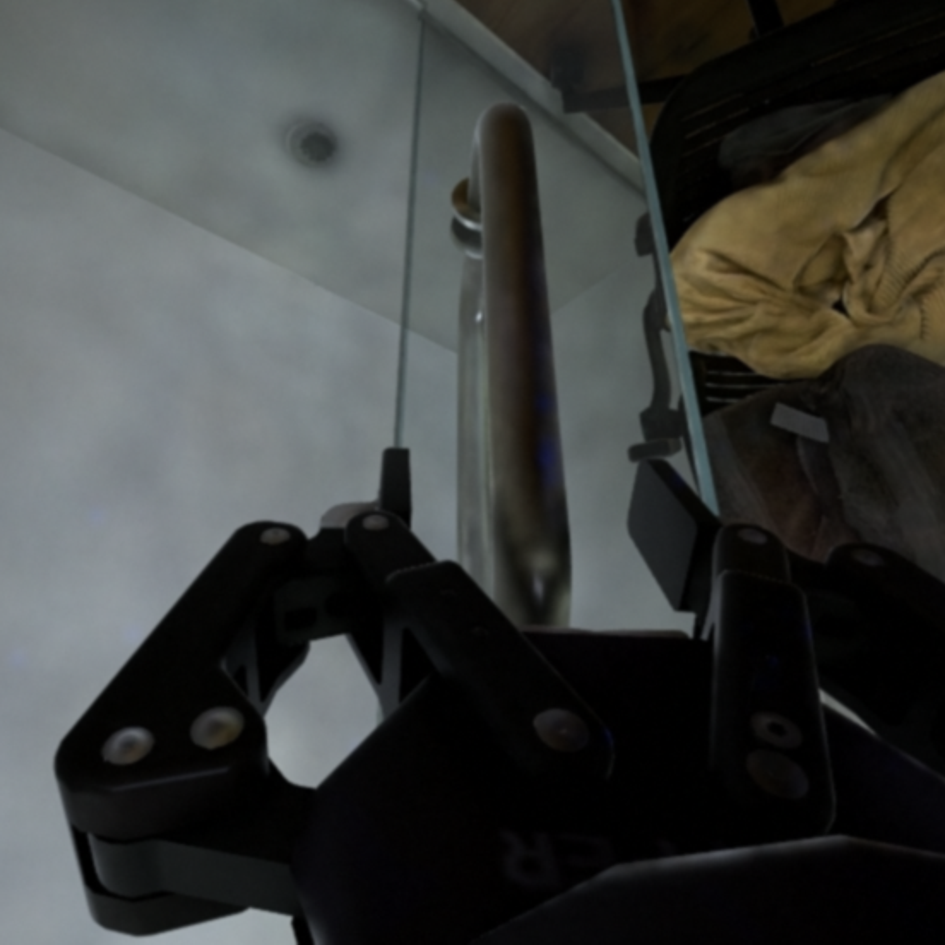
Operator: From the TCP, which is closer: the surface at [485, 173] or the surface at [497, 278]?
Options: the surface at [485, 173] | the surface at [497, 278]
Robot: the surface at [497, 278]
Operator: How far should the end effector advance along its axis to be level with the surface at [511, 255]?
Options: 4 cm | 1 cm | 2 cm | 6 cm
Robot: 4 cm
Operator: I want to point straight at the surface at [511, 255]. In my camera view, up or down?
Options: down | up
Robot: up
